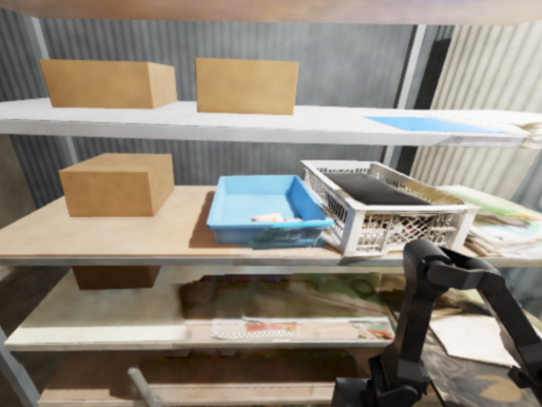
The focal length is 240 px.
Query: Estimate how far from the lens the stack packets near (516, 254) is. Tell me briefly.
Result: Around 0.687 meters.
Query: The blue plastic crate near (283, 189) from the closed carton near (95, 180), distance? Answer in a sentence.
Result: My estimate is 0.684 meters.
Query: How far is the blue rectangular sheet near (431, 128) from me, looking through this camera? Tell me briefly.
Result: Around 0.591 meters.
Query: If I'm looking through this camera, how far away is the blue plastic crate near (283, 189)? Answer in a sentence.
Result: The depth is 1.032 meters.
Query: In this picture, how far from the camera is the closed carton near (95, 180)? Answer in a sentence.
Result: The camera is 0.725 meters from the closed carton near (95, 180).
Query: Which is further off, the spot at pixel (227, 121) or the spot at pixel (503, 254)? Answer in a sentence.
Result: The farther one is the spot at pixel (503, 254).
Query: what is distance of the white plastic crate near (461, 230) to the camera
Tell me briefly.
Result: About 0.696 meters from the camera.
Query: Camera distance of the spot at pixel (451, 219)? Tell me briefly.
Result: Somewhere near 0.687 meters.
